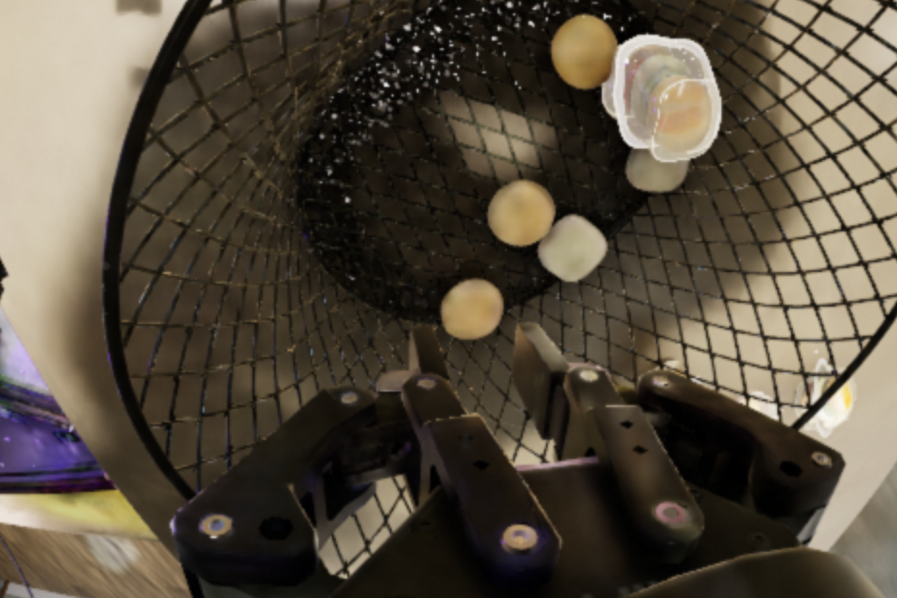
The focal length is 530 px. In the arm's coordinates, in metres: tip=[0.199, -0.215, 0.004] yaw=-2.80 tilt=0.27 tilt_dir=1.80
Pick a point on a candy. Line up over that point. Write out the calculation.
Candy: at (481, 313)
Where the gripper would land: (462, 303)
Error right in the image ≈ 0.008 m
Error up in the image ≈ -0.005 m
Image right, in the arm's axes = (cos(yaw), sin(yaw)) = (cos(-2.80), sin(-2.80)) = (-0.942, -0.335)
Image up, in the arm's axes = (-sin(yaw), cos(yaw)) = (0.335, -0.942)
Move = error right * image right + error up * image up = 0.008 * (-0.942, -0.335) + (-0.005) * (0.335, -0.942) = (-0.009, 0.002) m
Goal = tip + move = (0.199, -0.215) + (-0.009, 0.002) = (0.190, -0.213) m
Distance to move = sqrt((-0.009)^2 + 0.002^2) = 0.009 m
Already lined up (within 0.02 m)? 0.009 < 0.02, so yes
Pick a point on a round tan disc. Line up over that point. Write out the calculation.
Round tan disc: at (512, 209)
Where the gripper would land: (462, 303)
Error right in the image ≈ 0.014 m
Error up in the image ≈ 0.039 m
Image right, in the arm's axes = (cos(yaw), sin(yaw)) = (cos(-2.80), sin(-2.80)) = (-0.942, -0.335)
Image up, in the arm's axes = (-sin(yaw), cos(yaw)) = (0.335, -0.942)
Move = error right * image right + error up * image up = 0.014 * (-0.942, -0.335) + 0.039 * (0.335, -0.942) = (0.000, -0.041) m
Goal = tip + move = (0.199, -0.215) + (0.000, -0.041) = (0.199, -0.256) m
Distance to move = sqrt(0.000^2 + (-0.041)^2) = 0.041 m
Already lined up (within 0.02 m)? 0.041 >= 0.02, so no
